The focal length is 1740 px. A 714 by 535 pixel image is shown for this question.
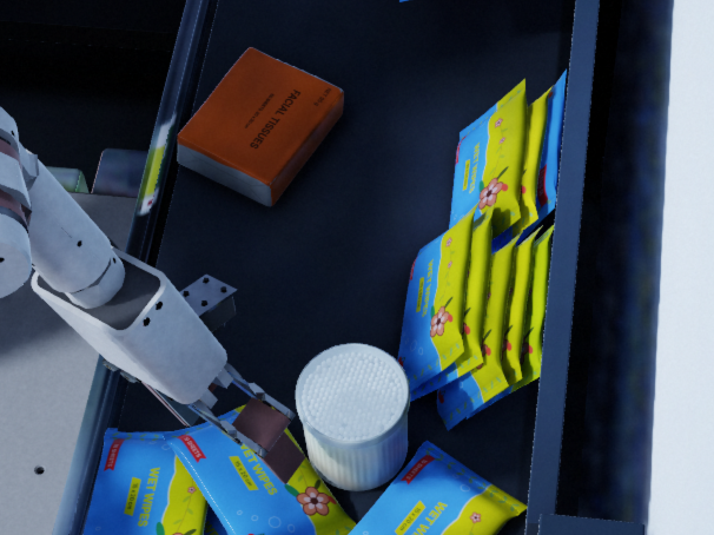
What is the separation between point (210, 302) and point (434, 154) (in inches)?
16.06

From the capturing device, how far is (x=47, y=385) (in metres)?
1.970

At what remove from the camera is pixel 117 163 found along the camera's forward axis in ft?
7.346

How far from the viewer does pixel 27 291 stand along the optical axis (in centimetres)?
204.1

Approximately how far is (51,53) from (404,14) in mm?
1210

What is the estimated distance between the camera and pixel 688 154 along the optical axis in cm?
81.9

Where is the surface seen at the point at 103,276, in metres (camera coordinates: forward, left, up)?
(0.933, 0.136, -0.005)

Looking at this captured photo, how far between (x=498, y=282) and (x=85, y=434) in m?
0.328

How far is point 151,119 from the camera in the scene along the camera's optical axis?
2485 millimetres

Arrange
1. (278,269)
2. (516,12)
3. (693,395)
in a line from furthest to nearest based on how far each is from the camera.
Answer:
(516,12) > (278,269) > (693,395)

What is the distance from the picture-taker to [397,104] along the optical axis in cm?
140.9

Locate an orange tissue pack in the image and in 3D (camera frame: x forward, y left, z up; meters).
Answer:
(298, 110), at (1.365, 0.046, 0.123)

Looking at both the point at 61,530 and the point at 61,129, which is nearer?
the point at 61,530

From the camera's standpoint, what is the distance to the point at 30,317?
6.631 feet

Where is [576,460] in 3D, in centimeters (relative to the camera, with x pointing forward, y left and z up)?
(232.3, -29.3, -25.7)

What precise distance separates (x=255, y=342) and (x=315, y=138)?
0.588ft

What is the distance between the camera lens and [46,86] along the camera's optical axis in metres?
2.528

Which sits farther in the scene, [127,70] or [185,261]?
[127,70]
